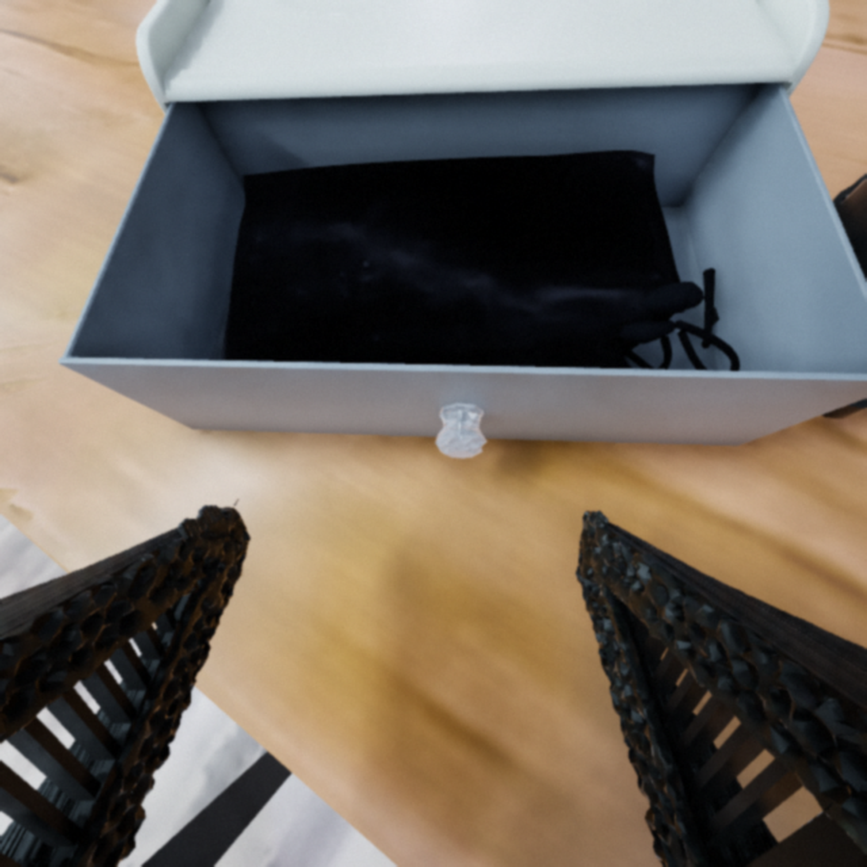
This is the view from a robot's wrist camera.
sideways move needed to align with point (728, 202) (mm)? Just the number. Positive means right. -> 135
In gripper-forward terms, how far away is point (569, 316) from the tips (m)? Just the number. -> 0.054
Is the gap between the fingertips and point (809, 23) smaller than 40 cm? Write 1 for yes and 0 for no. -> 1
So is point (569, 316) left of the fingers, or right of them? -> right
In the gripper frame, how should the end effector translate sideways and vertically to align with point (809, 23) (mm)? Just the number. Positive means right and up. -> (135, 135)
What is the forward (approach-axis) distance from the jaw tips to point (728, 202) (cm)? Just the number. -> 11.1
